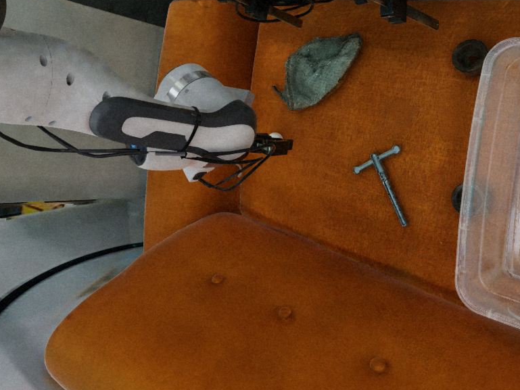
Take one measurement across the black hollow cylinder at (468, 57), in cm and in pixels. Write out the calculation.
True size ≈ 6.2 cm
Endpoints: (462, 74), (476, 39)
Apparent size = √((476 - 462)² + (74 - 39)²) = 38 px
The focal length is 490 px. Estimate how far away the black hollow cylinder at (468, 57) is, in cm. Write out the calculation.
Distance = focal length · true size / apparent size = 490 · 6.2 / 38 = 79.9 cm
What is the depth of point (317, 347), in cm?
78.1
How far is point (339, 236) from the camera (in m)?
1.043
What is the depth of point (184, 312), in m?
0.892
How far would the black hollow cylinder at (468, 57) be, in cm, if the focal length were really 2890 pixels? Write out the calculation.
Distance = focal length · true size / apparent size = 2890 · 6.2 / 38 = 471.5 cm
